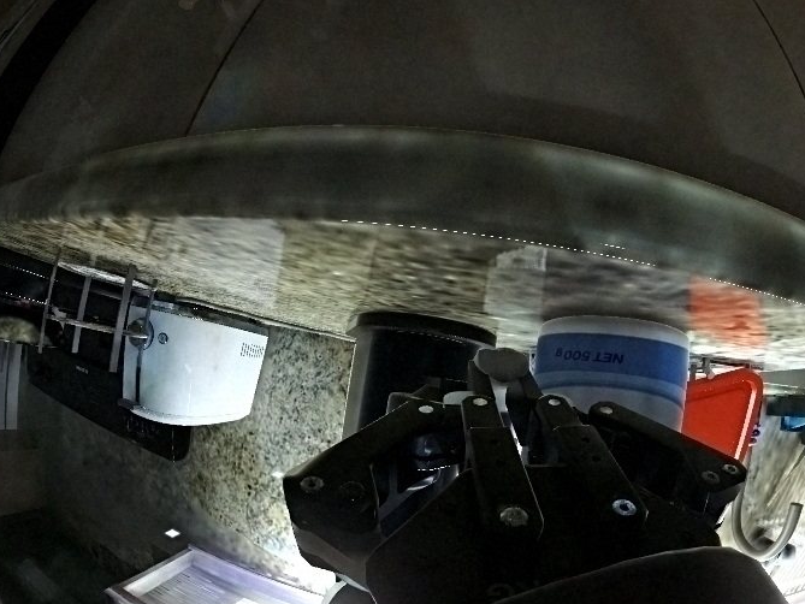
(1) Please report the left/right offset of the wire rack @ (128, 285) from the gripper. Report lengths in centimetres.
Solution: 29.7 cm left
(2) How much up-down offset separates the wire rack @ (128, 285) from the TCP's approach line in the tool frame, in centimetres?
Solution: 3.0 cm up
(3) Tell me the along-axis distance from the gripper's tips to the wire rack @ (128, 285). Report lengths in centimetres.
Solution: Roughly 10.4 cm
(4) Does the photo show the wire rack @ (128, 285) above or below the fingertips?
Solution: Above
